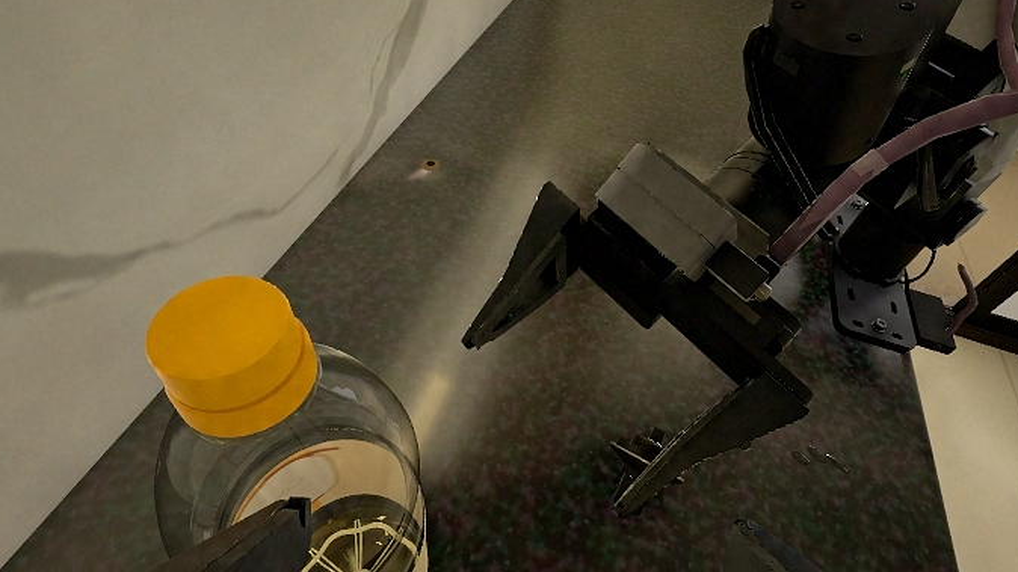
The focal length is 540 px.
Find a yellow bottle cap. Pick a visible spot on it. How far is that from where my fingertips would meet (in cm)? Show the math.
Where the fingertips would meet: pixel (516, 542), depth ≈ 9.0 cm
Yellow bottle cap: pixel (198, 347), depth ≈ 11.5 cm
Ahead = object depth − fingertip depth = 11.5 − 9.0 = 2.5 cm
Right of the fingertips ≈ -6.9 cm
Down from the fingertips ≈ -2.8 cm
Total distance = √(ahead² + right² + down²) = √(2.5² + (-6.9)² + (-2.8)²) = 7.9 cm
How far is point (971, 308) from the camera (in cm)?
52.1
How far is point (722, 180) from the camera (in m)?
0.256
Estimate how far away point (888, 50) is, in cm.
18.6
